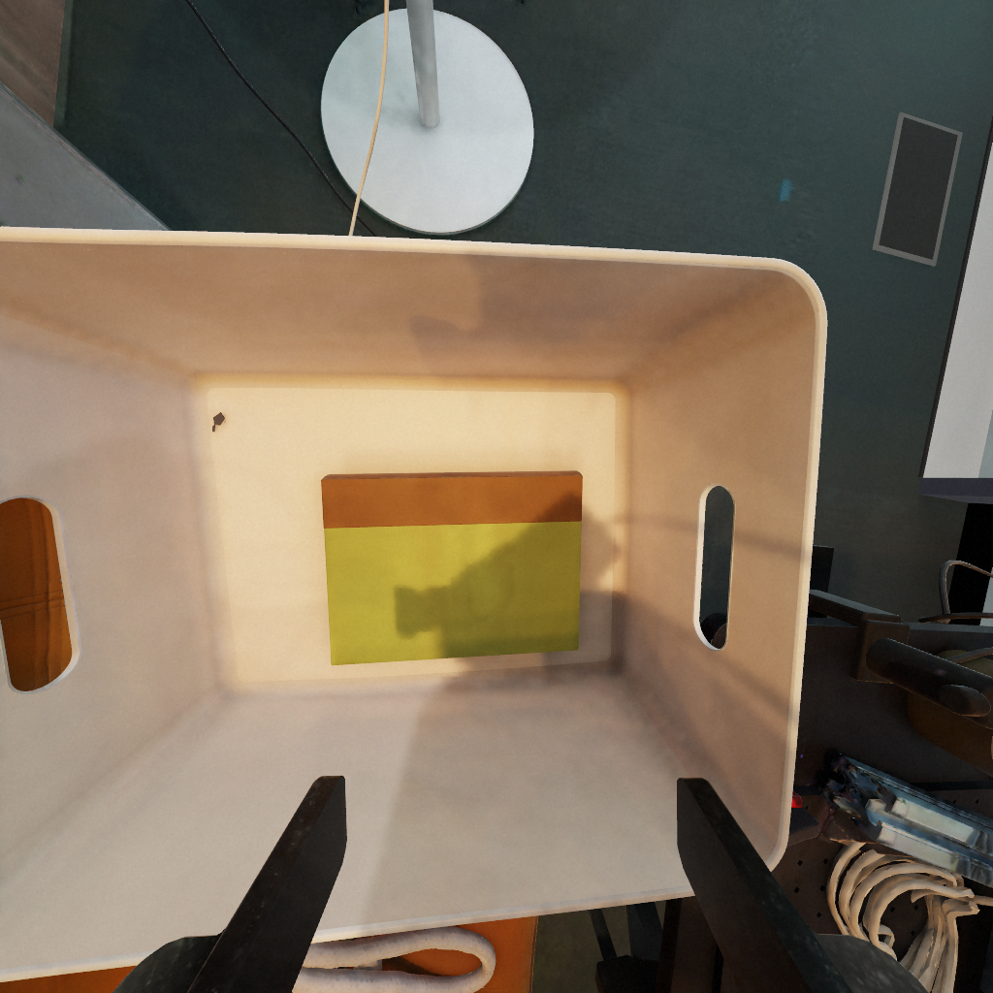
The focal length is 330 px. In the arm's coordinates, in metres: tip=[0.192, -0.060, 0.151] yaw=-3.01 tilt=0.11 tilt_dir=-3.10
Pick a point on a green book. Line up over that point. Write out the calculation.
Green book: pixel (430, 580)
Where the gripper would land: (478, 583)
Offset right in the picture ≈ -0.037 m
Offset up in the picture ≈ 0.004 m
Picture right, in the arm's axes = (cos(yaw), sin(yaw)) = (cos(-3.01), sin(-3.01)) = (-0.991, -0.131)
Picture up, in the arm's axes = (-sin(yaw), cos(yaw)) = (0.131, -0.991)
Move = offset right · picture right + offset up · picture up = -0.037 · (-0.991, -0.131) + 0.004 · (0.131, -0.991) = (0.037, 0.001) m
Target = tip + move = (0.192, -0.060) + (0.037, 0.001) = (0.229, -0.059) m
Distance to move = √(0.037² + 0.001²) = 0.037 m
Lined up already (within 0.02 m)? 0.037 ≥ 0.02, so no
